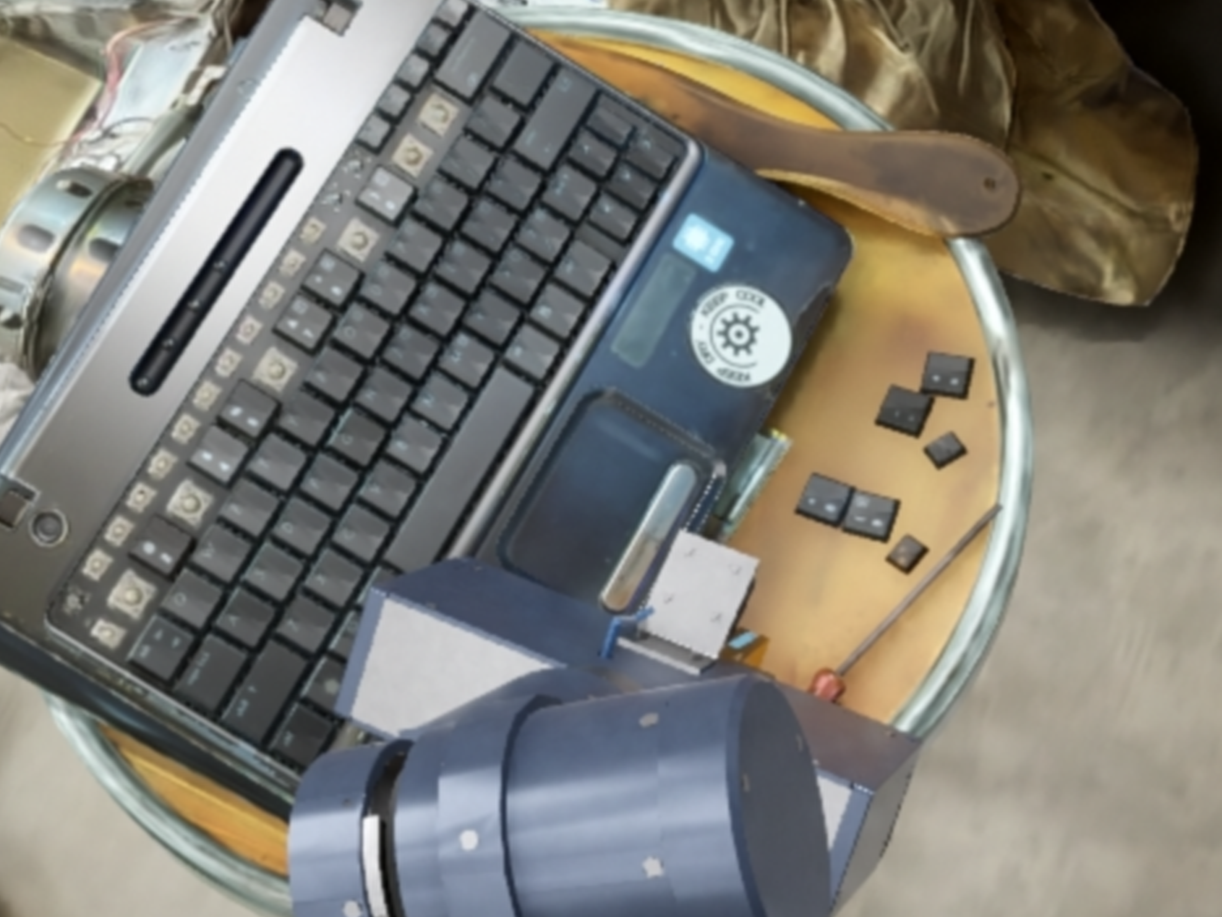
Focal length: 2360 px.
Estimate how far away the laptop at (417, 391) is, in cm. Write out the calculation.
Actual size ≈ 28.8 cm
Edge pixels: (198, 744), (611, 83)
Size in the image = √((611 - 198)² + (744 - 83)²) = 779 px
Depth = focal length · actual size / size in the image = 2360 · 28.8 / 779 = 87.3 cm
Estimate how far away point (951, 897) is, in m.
1.37
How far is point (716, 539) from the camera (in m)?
0.87
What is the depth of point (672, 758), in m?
0.49
